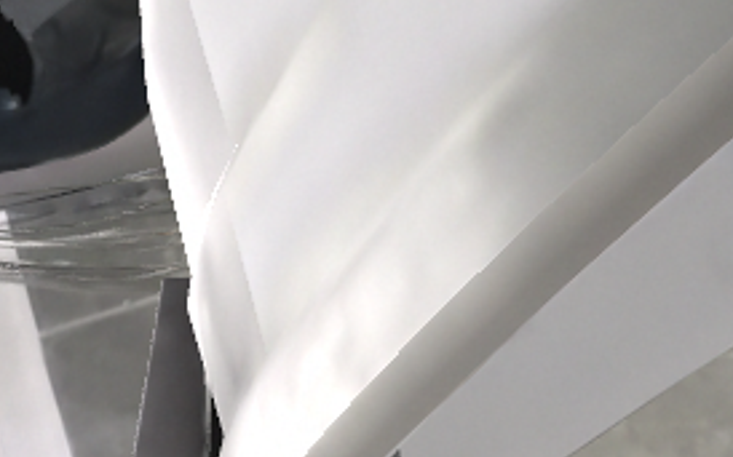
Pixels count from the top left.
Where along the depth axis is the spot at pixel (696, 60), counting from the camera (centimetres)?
7.2 cm
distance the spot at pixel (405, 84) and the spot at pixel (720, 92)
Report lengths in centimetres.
2.8 cm
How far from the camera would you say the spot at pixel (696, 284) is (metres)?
0.234 m
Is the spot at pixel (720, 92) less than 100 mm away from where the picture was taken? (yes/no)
yes
